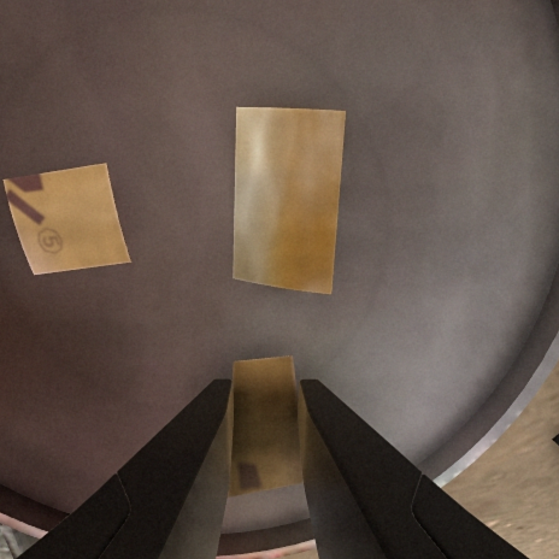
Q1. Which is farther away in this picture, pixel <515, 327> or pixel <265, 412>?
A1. pixel <515, 327>

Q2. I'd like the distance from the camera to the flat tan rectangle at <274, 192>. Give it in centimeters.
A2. ~10 cm

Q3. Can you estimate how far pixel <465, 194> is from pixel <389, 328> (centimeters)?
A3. ~4 cm

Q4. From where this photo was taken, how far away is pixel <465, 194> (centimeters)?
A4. ~10 cm

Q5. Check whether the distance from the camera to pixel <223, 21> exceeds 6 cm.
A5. yes

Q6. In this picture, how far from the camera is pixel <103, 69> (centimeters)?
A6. ~9 cm

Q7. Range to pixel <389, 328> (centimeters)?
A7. ~11 cm

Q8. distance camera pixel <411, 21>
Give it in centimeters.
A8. ~8 cm

